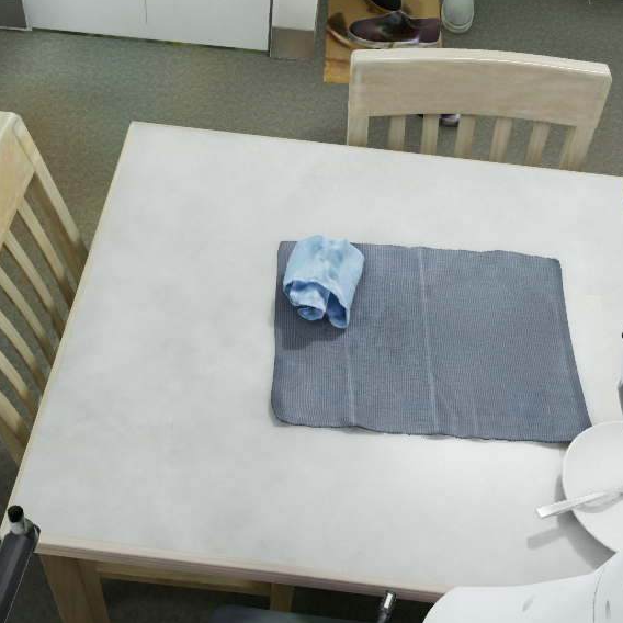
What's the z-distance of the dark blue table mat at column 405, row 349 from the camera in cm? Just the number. 136
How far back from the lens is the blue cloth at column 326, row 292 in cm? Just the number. 136
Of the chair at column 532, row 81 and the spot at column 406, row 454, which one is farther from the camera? chair at column 532, row 81
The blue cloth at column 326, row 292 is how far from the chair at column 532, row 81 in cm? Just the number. 55
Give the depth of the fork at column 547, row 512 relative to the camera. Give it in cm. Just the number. 119
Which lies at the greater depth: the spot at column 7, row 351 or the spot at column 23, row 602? spot at column 7, row 351
